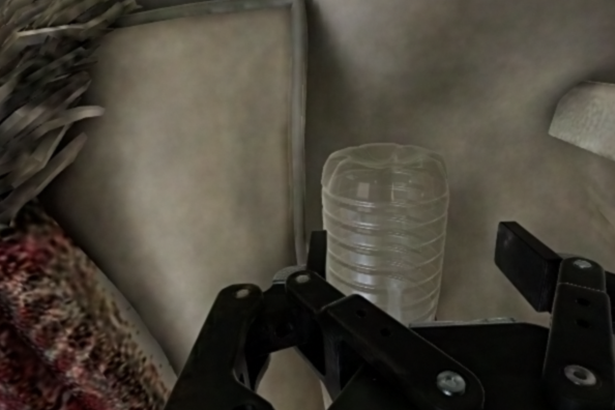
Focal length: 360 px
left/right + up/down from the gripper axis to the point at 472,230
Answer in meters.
Move the gripper 0.061 m to the right and 0.028 m down.

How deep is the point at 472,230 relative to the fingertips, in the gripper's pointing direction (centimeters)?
Around 6.8 cm to go.

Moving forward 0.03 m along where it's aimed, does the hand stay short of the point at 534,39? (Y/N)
N

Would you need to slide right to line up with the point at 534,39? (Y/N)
Y

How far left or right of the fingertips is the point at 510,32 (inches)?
Maybe 1.6 in to the right.

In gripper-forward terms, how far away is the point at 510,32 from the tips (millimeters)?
14 mm along the approach axis.

